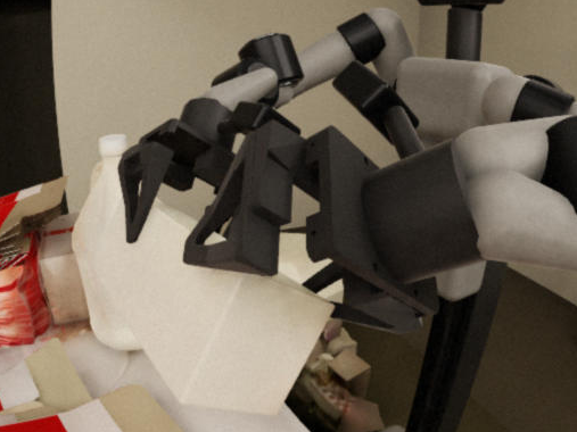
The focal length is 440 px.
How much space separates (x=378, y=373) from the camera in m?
1.87

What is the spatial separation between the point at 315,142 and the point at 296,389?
172.8 cm

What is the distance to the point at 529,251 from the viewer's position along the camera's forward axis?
0.16 metres

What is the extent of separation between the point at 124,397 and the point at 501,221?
1.578 feet

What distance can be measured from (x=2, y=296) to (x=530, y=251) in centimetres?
66.1

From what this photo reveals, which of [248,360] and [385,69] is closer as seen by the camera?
[248,360]

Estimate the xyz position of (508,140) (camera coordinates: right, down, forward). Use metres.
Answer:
(0.094, -0.034, 0.169)

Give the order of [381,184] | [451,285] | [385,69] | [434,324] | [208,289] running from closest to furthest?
[381,184]
[208,289]
[451,285]
[385,69]
[434,324]

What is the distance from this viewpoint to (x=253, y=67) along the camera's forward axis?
422 millimetres

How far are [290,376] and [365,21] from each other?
649mm

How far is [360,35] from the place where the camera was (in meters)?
0.71

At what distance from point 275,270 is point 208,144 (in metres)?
0.21

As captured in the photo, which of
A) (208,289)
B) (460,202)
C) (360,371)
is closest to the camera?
(460,202)

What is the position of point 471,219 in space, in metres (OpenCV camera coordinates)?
(0.072, 0.001, 0.160)

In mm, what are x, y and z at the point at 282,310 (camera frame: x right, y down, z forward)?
(-3, 53, 240)

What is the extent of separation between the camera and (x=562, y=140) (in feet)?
0.54

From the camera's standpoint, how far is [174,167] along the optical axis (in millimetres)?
389

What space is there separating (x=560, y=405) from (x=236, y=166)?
6.759 ft

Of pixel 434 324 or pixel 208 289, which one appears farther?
pixel 434 324

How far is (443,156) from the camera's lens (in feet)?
0.56

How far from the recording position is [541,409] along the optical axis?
5.142 feet

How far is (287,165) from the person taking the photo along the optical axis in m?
0.19

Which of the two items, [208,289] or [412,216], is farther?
[208,289]
